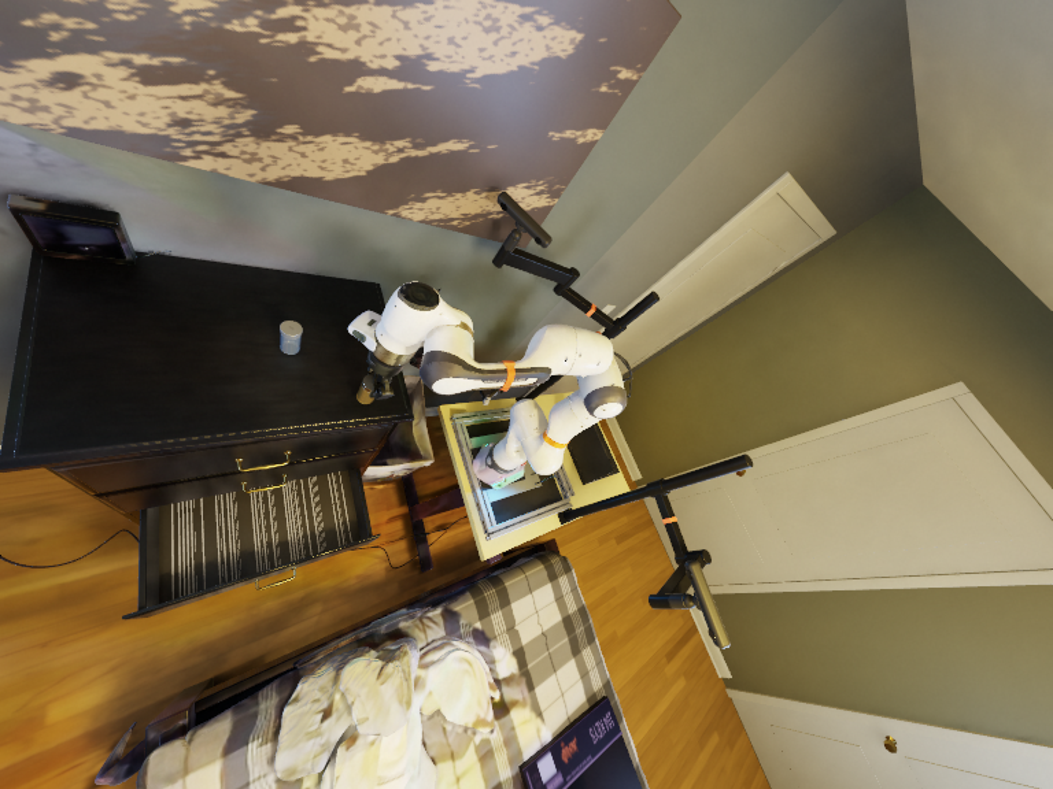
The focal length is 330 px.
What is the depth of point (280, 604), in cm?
148.9
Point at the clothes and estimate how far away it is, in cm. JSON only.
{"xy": [368, 696], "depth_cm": 93.8}
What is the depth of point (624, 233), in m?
1.297
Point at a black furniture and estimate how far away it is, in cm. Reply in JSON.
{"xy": [173, 491], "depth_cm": 84.6}
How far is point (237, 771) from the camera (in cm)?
87.1
